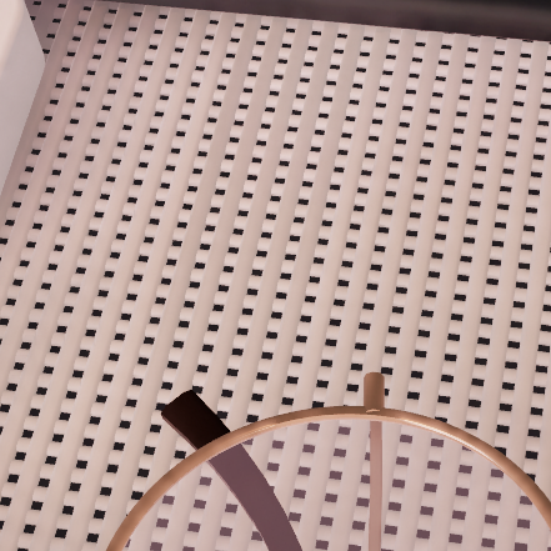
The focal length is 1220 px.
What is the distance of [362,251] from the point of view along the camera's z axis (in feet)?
0.72

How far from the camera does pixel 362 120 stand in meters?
0.24

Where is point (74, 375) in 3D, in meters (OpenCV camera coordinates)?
(-0.035, 0.017, 0.214)

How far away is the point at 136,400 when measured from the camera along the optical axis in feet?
0.69

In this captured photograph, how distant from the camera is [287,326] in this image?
212 millimetres

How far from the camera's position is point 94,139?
24.2cm

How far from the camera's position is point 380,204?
0.740ft

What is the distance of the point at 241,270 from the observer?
0.22m

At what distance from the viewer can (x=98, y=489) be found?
0.20 m

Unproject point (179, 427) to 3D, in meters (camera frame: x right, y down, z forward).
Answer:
(-0.011, 0.018, 0.144)

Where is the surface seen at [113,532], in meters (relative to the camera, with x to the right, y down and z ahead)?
(-0.026, 0.041, 0.194)

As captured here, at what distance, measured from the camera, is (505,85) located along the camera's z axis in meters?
0.24
